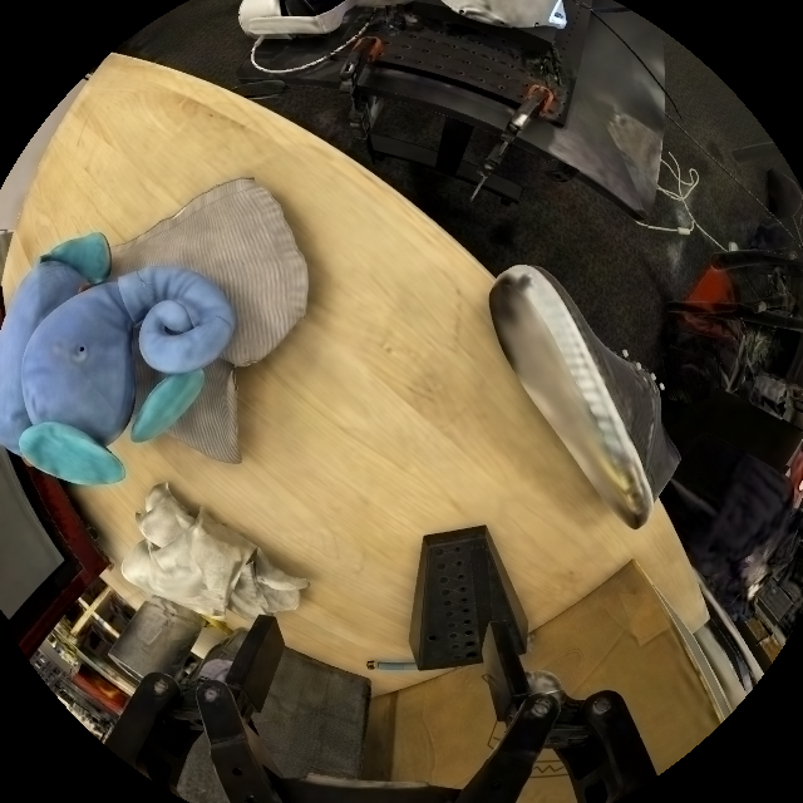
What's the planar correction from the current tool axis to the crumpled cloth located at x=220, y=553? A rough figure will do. Left by 16 cm and down by 7 cm.
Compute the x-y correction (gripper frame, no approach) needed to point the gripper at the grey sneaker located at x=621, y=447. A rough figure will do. Right by 13 cm and up by 6 cm.
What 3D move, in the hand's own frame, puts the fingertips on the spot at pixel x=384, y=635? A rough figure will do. Left by 1 cm, down by 23 cm and forward by 18 cm.
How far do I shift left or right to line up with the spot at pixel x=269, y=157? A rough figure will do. Left by 9 cm.
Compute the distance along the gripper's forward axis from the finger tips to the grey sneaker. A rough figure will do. 4 cm.
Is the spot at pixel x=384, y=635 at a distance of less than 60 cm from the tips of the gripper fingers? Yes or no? Yes.
